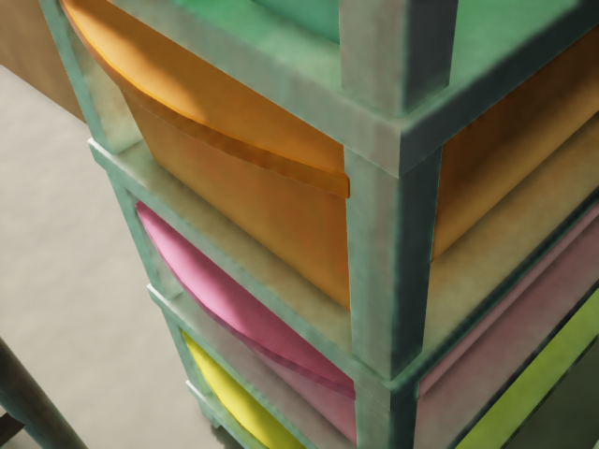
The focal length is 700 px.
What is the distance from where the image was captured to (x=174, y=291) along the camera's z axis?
0.569 meters

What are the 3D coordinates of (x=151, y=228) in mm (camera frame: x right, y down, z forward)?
(-98, 3, 459)

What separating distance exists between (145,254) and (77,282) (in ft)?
1.233

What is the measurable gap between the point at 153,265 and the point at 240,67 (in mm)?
308

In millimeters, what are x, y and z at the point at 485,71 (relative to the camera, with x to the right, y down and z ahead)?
(61, -50, 228)

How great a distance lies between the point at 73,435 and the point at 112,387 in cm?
19.9

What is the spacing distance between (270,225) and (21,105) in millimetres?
873

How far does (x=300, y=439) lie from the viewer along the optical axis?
1.633 feet

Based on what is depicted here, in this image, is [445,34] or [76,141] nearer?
[445,34]

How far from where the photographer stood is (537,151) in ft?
1.310

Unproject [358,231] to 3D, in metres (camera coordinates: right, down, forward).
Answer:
(0.023, 0.003, 0.269)

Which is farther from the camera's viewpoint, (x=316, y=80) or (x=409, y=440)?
(x=409, y=440)

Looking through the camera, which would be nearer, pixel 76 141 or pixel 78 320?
pixel 78 320

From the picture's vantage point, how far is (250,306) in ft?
1.351

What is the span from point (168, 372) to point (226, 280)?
400mm

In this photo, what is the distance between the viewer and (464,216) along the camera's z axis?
1.216 ft

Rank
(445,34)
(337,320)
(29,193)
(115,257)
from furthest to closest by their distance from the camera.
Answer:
(29,193) → (115,257) → (337,320) → (445,34)

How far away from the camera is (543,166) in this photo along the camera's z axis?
0.421m

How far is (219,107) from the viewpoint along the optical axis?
28.3 cm

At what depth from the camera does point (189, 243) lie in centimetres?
44.8

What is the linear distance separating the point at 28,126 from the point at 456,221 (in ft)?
2.870

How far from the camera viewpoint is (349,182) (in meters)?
0.253

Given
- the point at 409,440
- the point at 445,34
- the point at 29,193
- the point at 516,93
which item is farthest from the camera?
the point at 29,193
